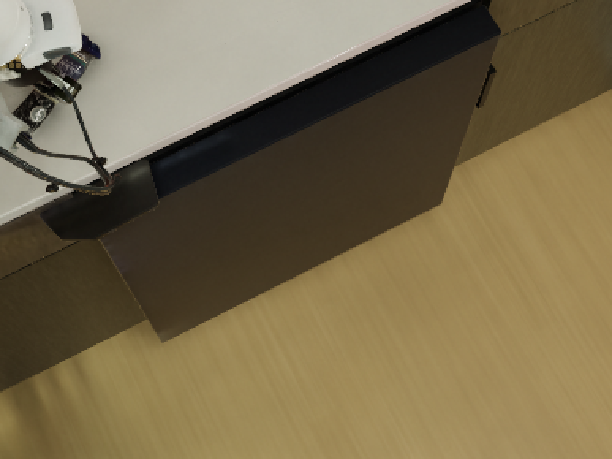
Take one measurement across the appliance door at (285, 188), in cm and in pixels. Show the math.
True size ≈ 59.8 cm
Edge pixels: (118, 272), (480, 91)
Size in the image = √((480 - 118)² + (272 - 91)²) = 405 px
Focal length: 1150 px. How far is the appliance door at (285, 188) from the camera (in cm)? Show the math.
Distance from the camera = focal length × true size / size in the image = 1150 × 59.8 / 405 = 169.8 cm
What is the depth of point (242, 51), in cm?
148.0
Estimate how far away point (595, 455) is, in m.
2.12
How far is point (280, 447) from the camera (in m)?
2.15
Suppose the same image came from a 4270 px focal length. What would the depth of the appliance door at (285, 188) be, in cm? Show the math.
Distance from the camera = focal length × true size / size in the image = 4270 × 59.8 / 405 = 630.5 cm
